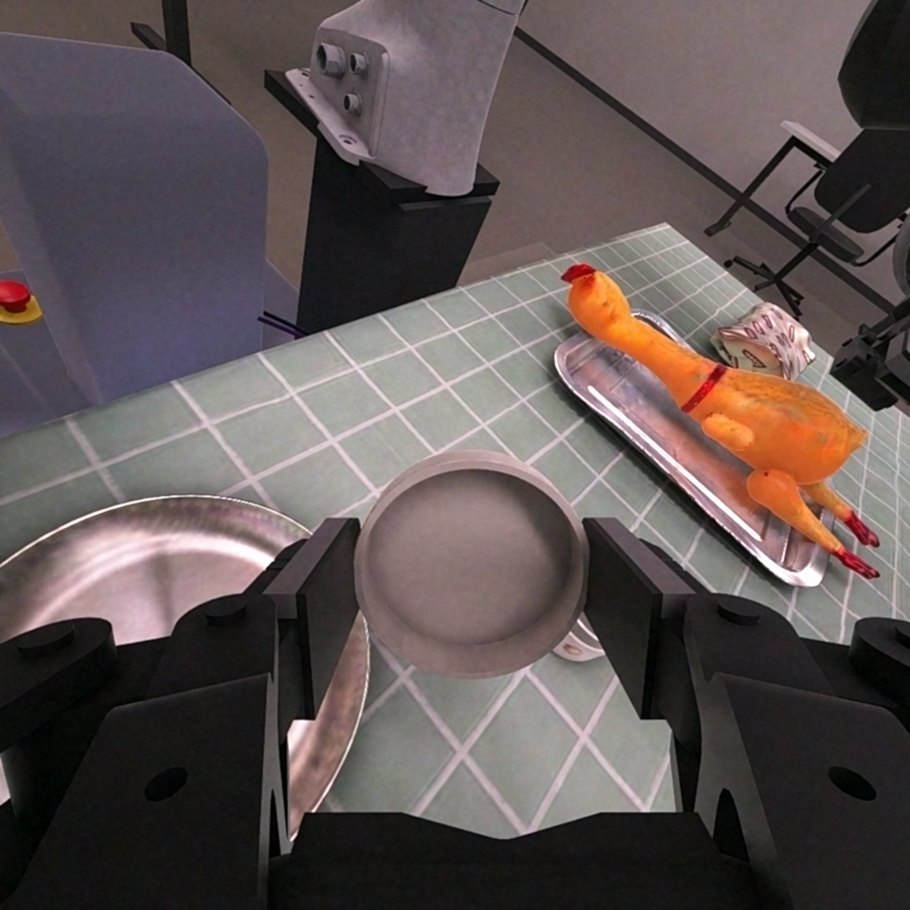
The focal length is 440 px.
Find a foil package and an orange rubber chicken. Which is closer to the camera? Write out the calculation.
Foil package: at (786, 347), depth ~ 48.1 cm
Orange rubber chicken: at (799, 427), depth ~ 30.9 cm
Compare the depths: 30.9 < 48.1
Closer: orange rubber chicken
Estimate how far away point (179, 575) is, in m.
0.179
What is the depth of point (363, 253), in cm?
48.5
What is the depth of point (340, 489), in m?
0.229
